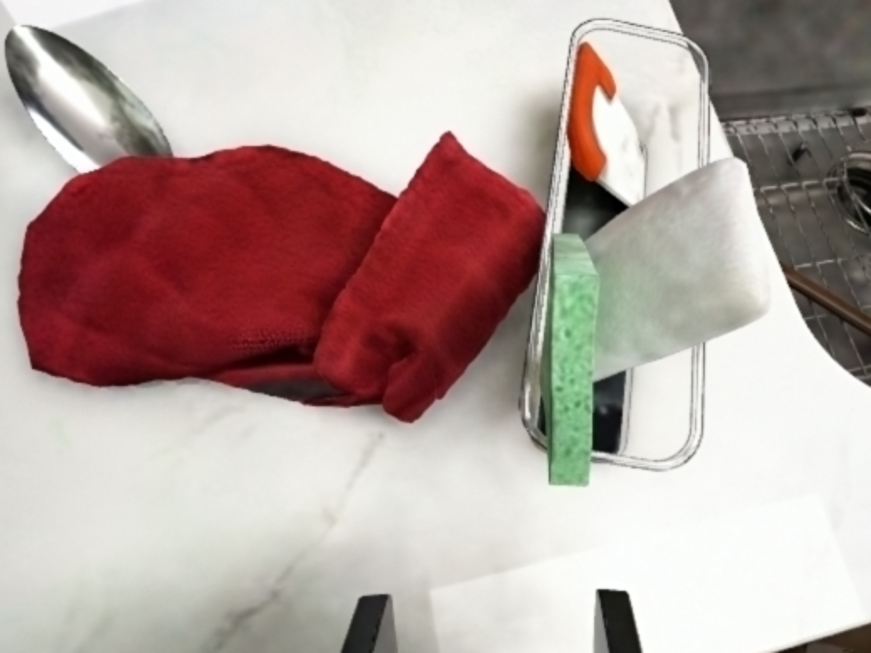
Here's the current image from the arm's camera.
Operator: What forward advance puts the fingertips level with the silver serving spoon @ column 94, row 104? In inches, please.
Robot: approx. 8.6in
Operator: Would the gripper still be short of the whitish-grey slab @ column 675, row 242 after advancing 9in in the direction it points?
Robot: no
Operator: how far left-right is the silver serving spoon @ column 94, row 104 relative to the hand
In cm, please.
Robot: 21.3cm to the left
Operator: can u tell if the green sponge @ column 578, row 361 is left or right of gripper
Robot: right
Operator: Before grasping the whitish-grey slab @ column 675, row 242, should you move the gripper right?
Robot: yes
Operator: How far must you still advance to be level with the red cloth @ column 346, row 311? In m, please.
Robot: approx. 0.125m
